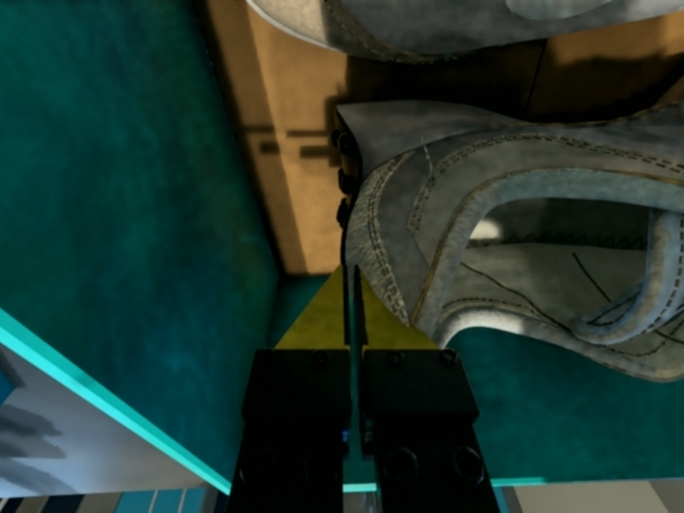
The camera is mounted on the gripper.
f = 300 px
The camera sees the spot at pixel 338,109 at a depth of 6 inches.
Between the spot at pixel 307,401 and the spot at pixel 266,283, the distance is 6 inches.
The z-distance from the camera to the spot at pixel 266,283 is 8 inches.
